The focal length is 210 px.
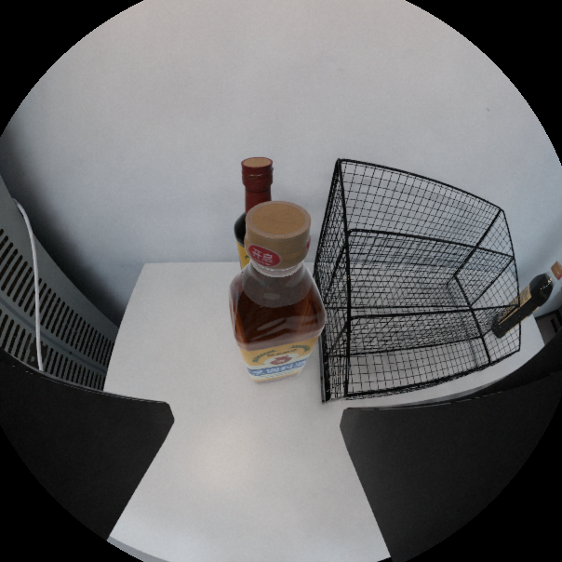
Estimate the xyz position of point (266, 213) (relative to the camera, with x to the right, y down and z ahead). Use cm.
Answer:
(-0.7, -3.4, 10.5)

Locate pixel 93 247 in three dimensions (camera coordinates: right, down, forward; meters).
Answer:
(-0.449, -0.082, 0.368)

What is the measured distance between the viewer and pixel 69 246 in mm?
353

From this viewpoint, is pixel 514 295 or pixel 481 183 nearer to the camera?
pixel 481 183

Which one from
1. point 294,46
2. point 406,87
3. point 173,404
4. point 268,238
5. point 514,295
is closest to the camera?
point 268,238

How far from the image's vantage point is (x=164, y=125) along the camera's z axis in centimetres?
20.7

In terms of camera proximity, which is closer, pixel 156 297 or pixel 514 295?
pixel 156 297

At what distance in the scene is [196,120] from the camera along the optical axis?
211 millimetres

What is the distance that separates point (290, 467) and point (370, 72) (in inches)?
20.72

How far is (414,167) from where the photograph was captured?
0.863 ft

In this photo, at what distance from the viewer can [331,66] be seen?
15.9cm

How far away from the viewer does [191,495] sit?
0.556 feet

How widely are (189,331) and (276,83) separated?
39.1 cm

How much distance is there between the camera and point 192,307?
1.188 feet

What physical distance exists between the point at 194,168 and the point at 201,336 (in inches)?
10.49

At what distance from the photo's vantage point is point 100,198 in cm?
27.7

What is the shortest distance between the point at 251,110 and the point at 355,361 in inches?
15.51
